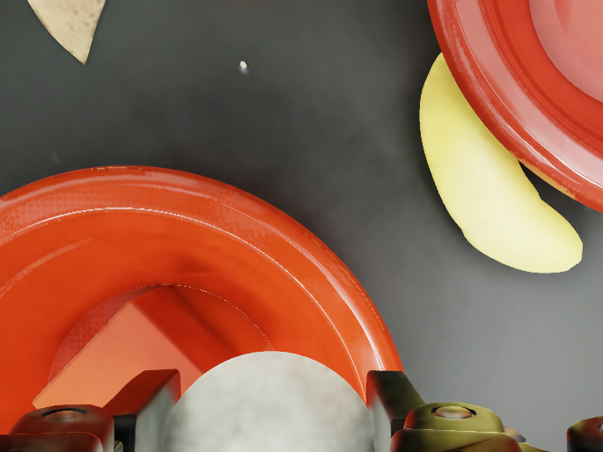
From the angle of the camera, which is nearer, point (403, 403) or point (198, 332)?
point (403, 403)

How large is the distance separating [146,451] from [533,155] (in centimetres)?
14.5

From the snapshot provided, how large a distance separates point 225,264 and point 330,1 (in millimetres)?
105

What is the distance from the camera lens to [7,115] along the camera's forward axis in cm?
26.4

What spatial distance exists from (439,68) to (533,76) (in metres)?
0.031

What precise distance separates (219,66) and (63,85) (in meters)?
0.060

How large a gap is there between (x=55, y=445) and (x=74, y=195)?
158 mm

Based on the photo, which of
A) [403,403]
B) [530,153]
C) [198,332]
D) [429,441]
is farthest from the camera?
[198,332]

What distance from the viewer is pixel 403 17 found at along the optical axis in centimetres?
25.4

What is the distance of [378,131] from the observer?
10.07 inches

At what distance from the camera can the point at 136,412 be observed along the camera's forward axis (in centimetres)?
9.7

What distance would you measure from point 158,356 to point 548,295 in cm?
14.1

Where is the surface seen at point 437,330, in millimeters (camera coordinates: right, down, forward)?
(50, 39, 257)

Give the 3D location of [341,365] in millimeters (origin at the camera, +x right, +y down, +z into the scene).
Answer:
(12, 43, 214)

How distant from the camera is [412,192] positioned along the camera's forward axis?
25.6 centimetres

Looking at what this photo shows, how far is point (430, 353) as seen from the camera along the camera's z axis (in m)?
0.257

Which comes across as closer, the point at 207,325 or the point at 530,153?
the point at 530,153

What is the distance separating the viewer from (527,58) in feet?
0.748

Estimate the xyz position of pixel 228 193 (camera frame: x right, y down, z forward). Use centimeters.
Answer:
(-2.2, -1.0, 20.8)

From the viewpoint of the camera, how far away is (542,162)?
0.664 feet

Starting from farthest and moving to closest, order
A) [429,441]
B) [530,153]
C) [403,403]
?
[530,153]
[403,403]
[429,441]

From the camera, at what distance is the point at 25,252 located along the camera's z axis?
221mm
